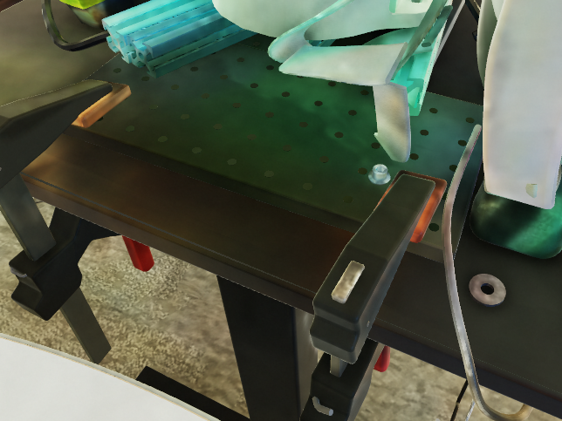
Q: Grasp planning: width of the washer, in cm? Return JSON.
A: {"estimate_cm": 1.9}
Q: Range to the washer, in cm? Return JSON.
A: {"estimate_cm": 26.8}
